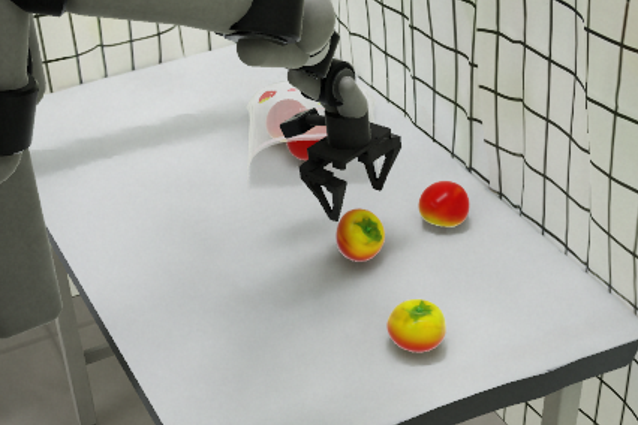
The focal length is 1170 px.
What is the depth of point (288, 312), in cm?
154.4
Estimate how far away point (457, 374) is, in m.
1.437
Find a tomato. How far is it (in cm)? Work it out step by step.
Location: (403, 323)
Opposite edges: (386, 325), (445, 325)
Size in the image = 445 - 386 = 59 px
Physical size ~ 7.4 cm
Distance = focal length * physical size / size in the image = 1170 * 7.4 / 59 = 146.7 cm
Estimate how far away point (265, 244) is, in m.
1.663
